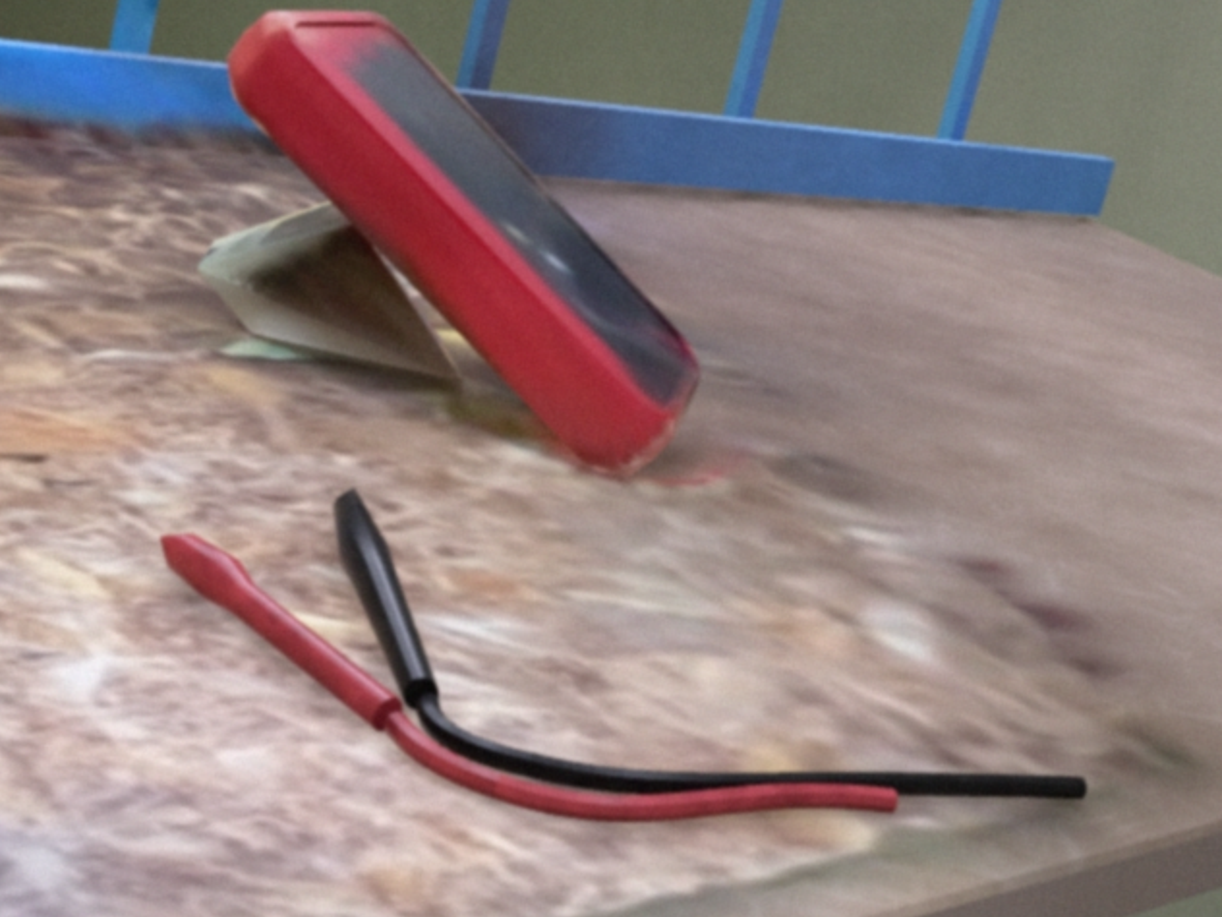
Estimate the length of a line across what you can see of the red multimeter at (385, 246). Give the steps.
Real span ≈ 17.4 cm
Edges: (228, 76), (589, 466)
Span in the image = √((589 - 228)² + (466 - 76)²) = 531 px
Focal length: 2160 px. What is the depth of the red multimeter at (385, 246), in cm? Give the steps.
Distance = focal length · real span / span in the image = 2160 · 17.4 / 531 = 70.8 cm
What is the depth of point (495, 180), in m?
0.750
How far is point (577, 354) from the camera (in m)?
0.703
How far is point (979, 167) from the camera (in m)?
1.459
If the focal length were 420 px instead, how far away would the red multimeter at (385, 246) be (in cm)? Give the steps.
Distance = focal length · real span / span in the image = 420 · 17.4 / 531 = 13.8 cm
